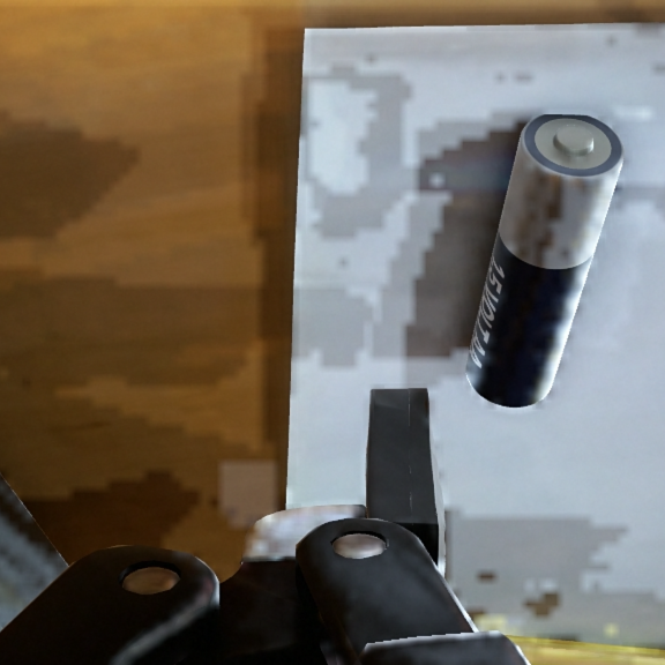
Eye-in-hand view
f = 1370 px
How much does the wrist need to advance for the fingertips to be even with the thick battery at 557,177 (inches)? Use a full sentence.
The fingertips would come level with the thick battery at 557,177 after a forward move of 1.0 in.
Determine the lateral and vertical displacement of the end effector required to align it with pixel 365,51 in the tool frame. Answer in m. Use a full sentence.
The alignment correction needed for pixel 365,51 in the gripper's frame is 0.023 m left and 0.045 m up.
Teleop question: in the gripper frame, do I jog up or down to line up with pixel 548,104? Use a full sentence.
In gripper coordinates, pointing straight at pixel 548,104 requires the gripper to move up.
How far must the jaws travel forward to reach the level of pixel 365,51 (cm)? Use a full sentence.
The remaining forward travel before the fingers are even with pixel 365,51 is 2.8 cm.
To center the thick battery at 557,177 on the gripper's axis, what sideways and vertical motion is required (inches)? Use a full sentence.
To line the gripper up with the thick battery at 557,177 in its own frame, it should move 0.1 in right and 1.2 in up.
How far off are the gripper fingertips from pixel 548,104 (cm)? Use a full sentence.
The gap from the gripper tips to pixel 548,104 is around 5.1 cm.
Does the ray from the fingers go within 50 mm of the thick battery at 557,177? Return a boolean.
true
